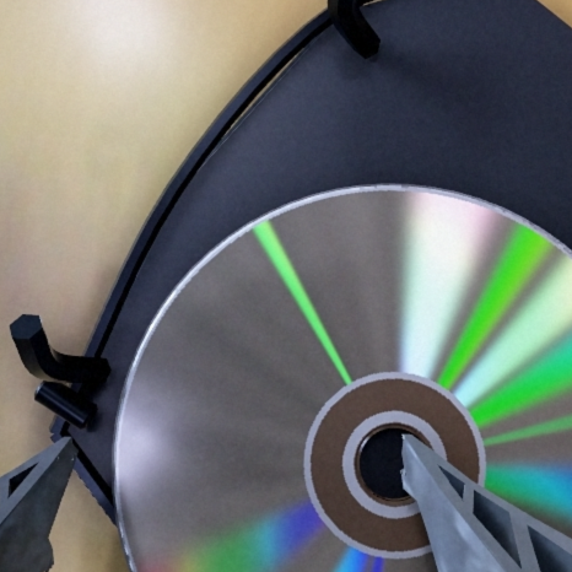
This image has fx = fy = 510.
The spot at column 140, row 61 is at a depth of 11.9 cm.
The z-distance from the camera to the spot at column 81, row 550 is 12.1 cm.
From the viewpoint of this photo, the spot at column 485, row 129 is 11.8 cm away.
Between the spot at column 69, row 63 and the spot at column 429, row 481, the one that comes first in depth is the spot at column 429, row 481.
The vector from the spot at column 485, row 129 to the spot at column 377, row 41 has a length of 3.2 cm.
